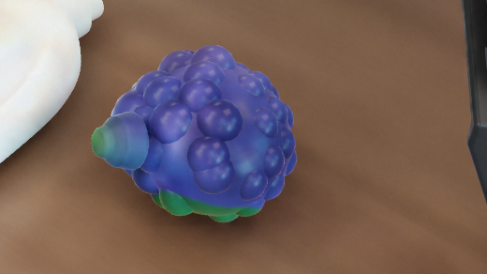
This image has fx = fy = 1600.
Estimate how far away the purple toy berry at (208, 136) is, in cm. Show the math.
Actual size: about 5.4 cm
Edges: (138, 80), (279, 194)
Apparent size = sqrt((279 - 138)^2 + (194 - 80)^2) = 181 px
Distance = focal length * actual size / apparent size = 1600 * 5.4 / 181 = 47.7 cm
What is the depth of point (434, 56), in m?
0.55
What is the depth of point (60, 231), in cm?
49.0
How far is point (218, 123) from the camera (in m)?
0.46
